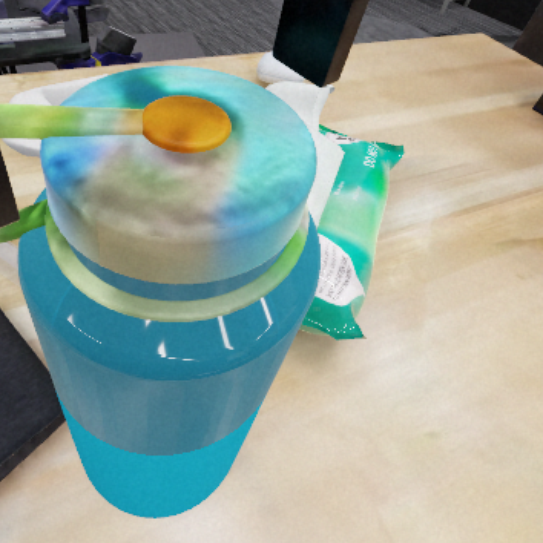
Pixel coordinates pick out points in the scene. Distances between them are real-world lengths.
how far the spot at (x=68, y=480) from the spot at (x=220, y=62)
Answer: 47.8 cm
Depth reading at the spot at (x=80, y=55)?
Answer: 59.0 cm
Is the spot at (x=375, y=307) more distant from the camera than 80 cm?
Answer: no
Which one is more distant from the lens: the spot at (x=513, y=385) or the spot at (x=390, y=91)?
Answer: the spot at (x=390, y=91)
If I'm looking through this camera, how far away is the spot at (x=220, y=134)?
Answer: 9.4 cm
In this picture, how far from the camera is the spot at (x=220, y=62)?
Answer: 51.4 cm
